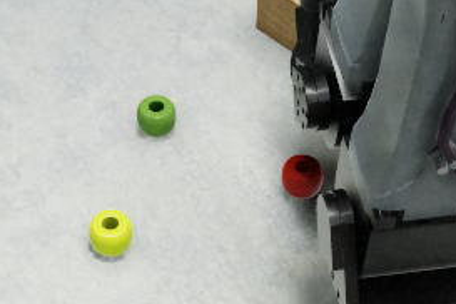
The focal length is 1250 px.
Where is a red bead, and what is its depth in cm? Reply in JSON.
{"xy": [294, 182], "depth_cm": 83.9}
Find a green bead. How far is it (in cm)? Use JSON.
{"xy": [159, 116], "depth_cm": 88.1}
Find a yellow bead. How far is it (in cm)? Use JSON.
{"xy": [114, 231], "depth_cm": 80.4}
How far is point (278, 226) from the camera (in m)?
0.83
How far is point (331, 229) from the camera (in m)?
0.66
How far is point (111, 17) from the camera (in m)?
0.99
